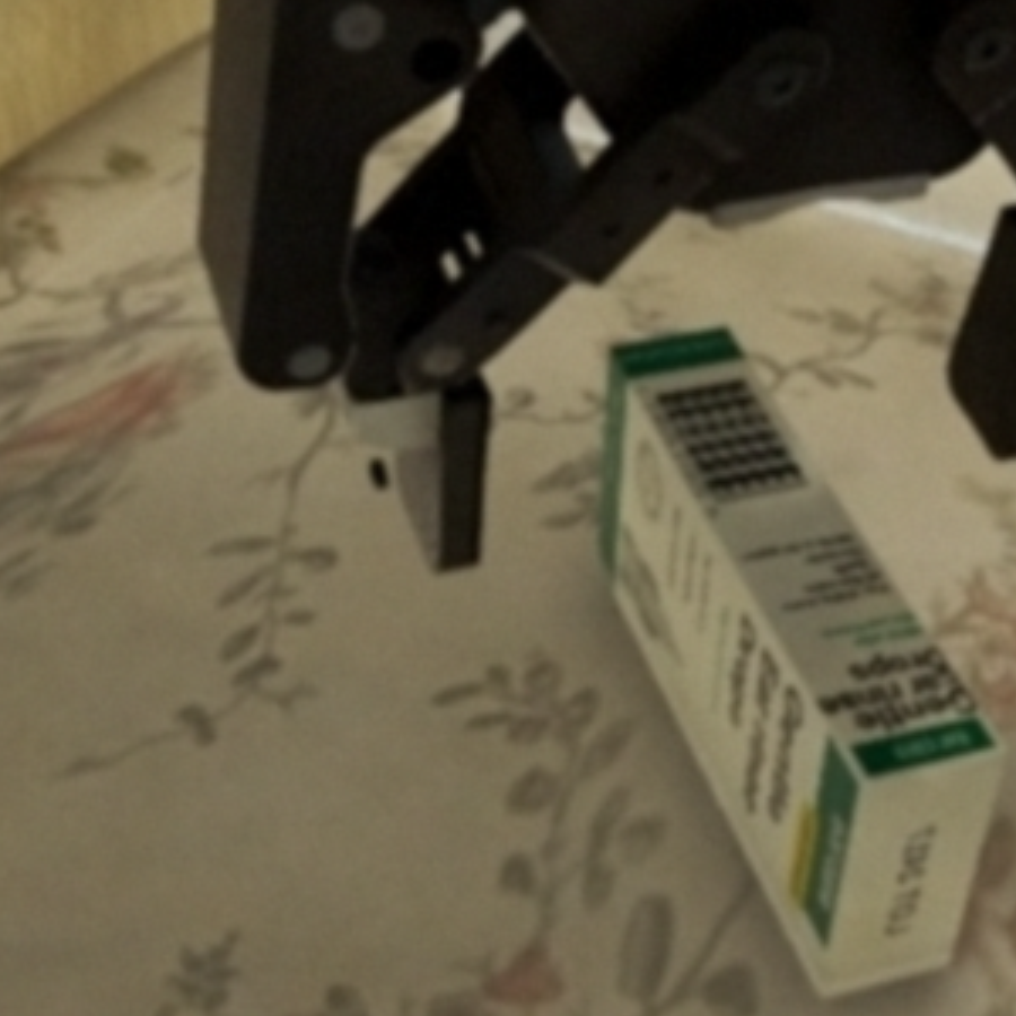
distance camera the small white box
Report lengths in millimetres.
299 mm.

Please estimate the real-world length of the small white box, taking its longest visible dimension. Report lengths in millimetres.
111 mm.

